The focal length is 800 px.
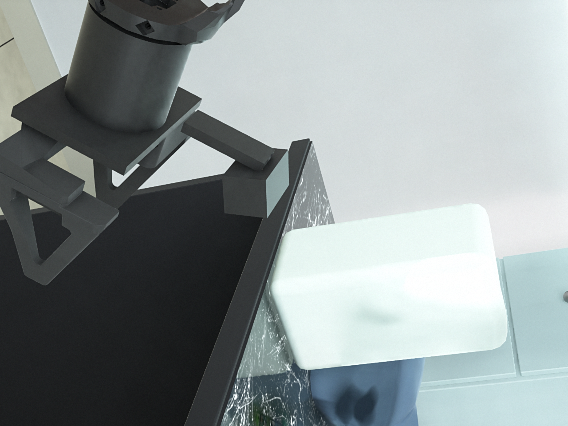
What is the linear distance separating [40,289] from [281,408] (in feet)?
2.093

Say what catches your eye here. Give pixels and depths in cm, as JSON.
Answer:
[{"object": "white storage container", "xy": [371, 309], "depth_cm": 78.0}]

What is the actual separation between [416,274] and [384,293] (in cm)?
3.7

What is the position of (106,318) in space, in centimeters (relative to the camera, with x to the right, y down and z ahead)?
(-28.6, 17.0, 128.6)

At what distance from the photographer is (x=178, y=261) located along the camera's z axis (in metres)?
1.210

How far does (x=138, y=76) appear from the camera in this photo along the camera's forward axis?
401 millimetres

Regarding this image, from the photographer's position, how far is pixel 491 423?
1.423 metres

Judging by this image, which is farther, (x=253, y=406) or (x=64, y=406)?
(x=64, y=406)

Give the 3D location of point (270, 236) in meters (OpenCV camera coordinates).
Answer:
(-0.015, 0.026, 0.879)

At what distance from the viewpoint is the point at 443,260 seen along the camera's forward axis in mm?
751

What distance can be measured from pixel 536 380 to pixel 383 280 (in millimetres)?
724

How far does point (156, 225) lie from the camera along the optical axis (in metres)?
1.186

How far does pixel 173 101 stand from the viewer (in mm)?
465

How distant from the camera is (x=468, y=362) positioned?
4.699 ft

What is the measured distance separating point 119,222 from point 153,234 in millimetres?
55

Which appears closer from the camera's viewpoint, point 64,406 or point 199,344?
point 199,344

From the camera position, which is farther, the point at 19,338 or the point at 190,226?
the point at 19,338

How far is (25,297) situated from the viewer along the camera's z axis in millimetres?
1292
